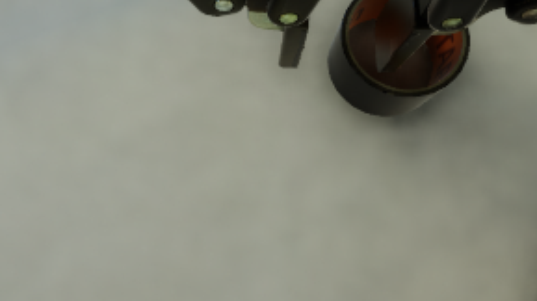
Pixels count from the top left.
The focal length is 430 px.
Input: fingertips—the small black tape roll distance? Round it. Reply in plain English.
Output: The gap from the gripper tips to the small black tape roll is around 1 cm.
